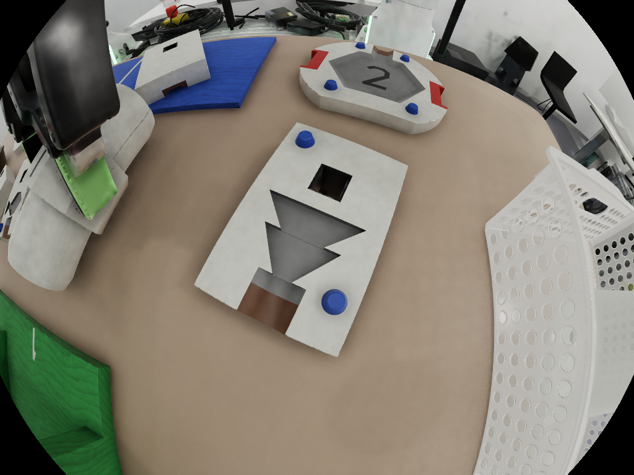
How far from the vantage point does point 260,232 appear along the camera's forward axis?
100 millimetres

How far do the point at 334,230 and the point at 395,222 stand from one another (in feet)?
0.146

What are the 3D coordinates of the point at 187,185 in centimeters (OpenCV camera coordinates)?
(-8.1, -3.3, 13.1)

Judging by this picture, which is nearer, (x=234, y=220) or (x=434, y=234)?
(x=234, y=220)

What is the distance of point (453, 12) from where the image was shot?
0.298 m

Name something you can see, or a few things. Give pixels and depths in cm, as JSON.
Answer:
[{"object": "white plastic basket", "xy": [528, 306], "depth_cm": 8.2}, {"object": "off-white rectangular block", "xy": [302, 273], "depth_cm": 9.8}, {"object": "blue board", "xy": [230, 83], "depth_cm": 15.8}, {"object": "small power brick", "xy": [305, 23], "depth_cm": 45.4}]

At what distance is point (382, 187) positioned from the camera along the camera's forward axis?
111mm

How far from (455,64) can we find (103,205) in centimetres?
113.8

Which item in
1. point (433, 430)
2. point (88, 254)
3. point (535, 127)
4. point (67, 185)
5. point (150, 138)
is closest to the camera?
point (67, 185)

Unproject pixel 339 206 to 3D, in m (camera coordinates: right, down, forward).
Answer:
(0.010, -0.014, 0.106)

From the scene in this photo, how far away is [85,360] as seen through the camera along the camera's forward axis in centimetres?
7.8

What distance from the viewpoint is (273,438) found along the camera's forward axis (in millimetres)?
87

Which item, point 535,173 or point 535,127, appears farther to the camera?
point 535,127

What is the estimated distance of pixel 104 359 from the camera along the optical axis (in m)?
0.090

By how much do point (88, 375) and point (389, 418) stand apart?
17.1cm

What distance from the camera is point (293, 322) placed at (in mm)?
88

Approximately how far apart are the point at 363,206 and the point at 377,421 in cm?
10.9

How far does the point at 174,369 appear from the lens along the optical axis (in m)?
0.095
